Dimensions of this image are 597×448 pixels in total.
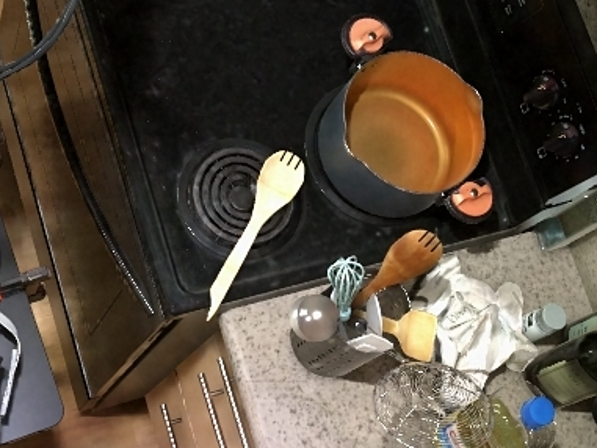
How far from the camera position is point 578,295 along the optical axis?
6.165 ft

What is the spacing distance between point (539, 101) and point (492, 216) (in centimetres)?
24.0

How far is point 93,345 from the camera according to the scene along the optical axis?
6.965 feet

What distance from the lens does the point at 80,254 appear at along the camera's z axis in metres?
2.059

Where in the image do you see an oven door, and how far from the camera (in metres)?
(104, 314), 1.985 metres

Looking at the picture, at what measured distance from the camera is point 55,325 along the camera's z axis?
2416mm

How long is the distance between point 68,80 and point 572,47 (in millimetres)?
800

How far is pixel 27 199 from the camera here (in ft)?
7.925

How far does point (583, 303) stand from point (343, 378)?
445 mm

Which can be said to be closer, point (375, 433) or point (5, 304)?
point (5, 304)

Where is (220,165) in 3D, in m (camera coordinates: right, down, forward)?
(-0.113, -0.086, 1.694)

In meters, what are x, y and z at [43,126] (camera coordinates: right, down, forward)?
(-0.460, -0.178, 2.128)

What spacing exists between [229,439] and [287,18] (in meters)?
0.681

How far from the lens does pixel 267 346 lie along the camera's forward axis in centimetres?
169.0

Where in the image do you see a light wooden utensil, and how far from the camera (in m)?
(276, 187), 1.706 m

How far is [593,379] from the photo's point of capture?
64.98 inches

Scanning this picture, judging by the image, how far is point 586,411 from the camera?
1819mm

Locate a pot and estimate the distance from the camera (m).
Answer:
(395, 127), 1.800 m
